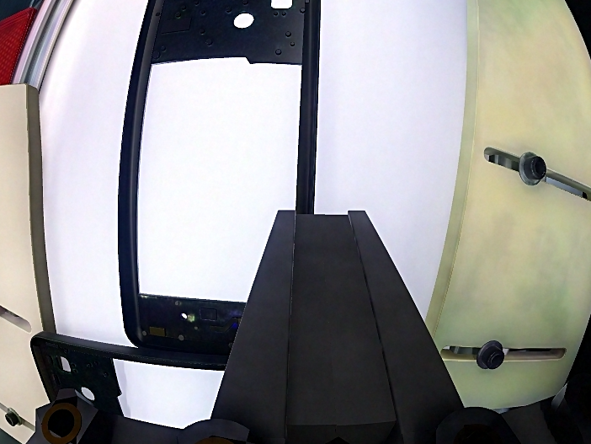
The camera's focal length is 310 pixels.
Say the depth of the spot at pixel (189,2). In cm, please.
It's 11 centimeters away.
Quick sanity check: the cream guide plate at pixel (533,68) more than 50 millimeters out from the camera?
yes
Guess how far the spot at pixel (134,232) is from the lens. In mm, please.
Close to 119 millimeters.
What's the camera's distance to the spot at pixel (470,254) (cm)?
It's roughly 11 centimeters from the lens.
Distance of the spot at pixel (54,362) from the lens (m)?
That's 0.11 meters.
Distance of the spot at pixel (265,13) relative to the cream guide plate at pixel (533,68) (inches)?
Roughly 5 inches in a straight line.
